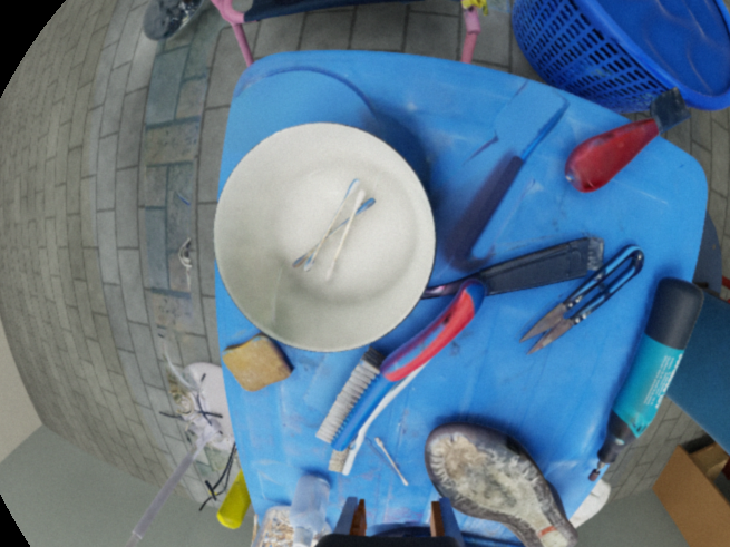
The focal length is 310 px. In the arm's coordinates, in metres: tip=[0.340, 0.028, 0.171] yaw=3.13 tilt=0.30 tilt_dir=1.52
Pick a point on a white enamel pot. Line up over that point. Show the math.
White enamel pot: pixel (379, 280)
Going straight down, the gripper lands at: (402, 375)
Error right in the image ≈ -0.015 m
Error up in the image ≈ 0.065 m
Image right, in the arm's axes = (cos(yaw), sin(yaw)) = (cos(3.13), sin(3.13)) = (-1.000, 0.012)
Image up, in the arm's axes = (-sin(yaw), cos(yaw)) = (-0.012, -1.000)
Move = error right × image right + error up × image up = -0.015 × (-1.000, 0.012) + 0.065 × (-0.012, -1.000) = (0.014, -0.065) m
Goal = tip + move = (0.340, 0.028) + (0.014, -0.065) = (0.354, -0.037) m
Length of the move = √(0.014² + (-0.065)²) = 0.066 m
Lined up already (within 0.02 m)? 0.066 ≥ 0.02, so no
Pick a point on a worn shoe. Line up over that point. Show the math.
Worn shoe: pixel (492, 486)
Going straight down, the gripper lands at: (402, 375)
Error right in the image ≈ 0.073 m
Error up in the image ≈ -0.097 m
Image right, in the arm's axes = (cos(yaw), sin(yaw)) = (cos(3.13), sin(3.13)) = (-1.000, 0.012)
Image up, in the arm's axes = (-sin(yaw), cos(yaw)) = (-0.012, -1.000)
Move = error right × image right + error up × image up = 0.073 × (-1.000, 0.012) + (-0.097) × (-0.012, -1.000) = (-0.072, 0.098) m
Goal = tip + move = (0.340, 0.028) + (-0.072, 0.098) = (0.268, 0.126) m
Length of the move = √((-0.072)² + 0.098²) = 0.122 m
Lined up already (within 0.02 m)? 0.122 ≥ 0.02, so no
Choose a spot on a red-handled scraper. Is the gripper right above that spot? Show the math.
Red-handled scraper: pixel (604, 149)
Going straight down, the gripper lands at: (402, 375)
Error right in the image ≈ 0.129 m
Error up in the image ≈ 0.158 m
Image right, in the arm's axes = (cos(yaw), sin(yaw)) = (cos(3.13), sin(3.13)) = (-1.000, 0.012)
Image up, in the arm's axes = (-sin(yaw), cos(yaw)) = (-0.012, -1.000)
Move = error right × image right + error up × image up = 0.129 × (-1.000, 0.012) + 0.158 × (-0.012, -1.000) = (-0.131, -0.156) m
Goal = tip + move = (0.340, 0.028) + (-0.131, -0.156) = (0.209, -0.128) m
Length of the move = √((-0.131)² + (-0.156)²) = 0.204 m
Lined up (within 0.02 m)? 0.204 ≥ 0.02, so no
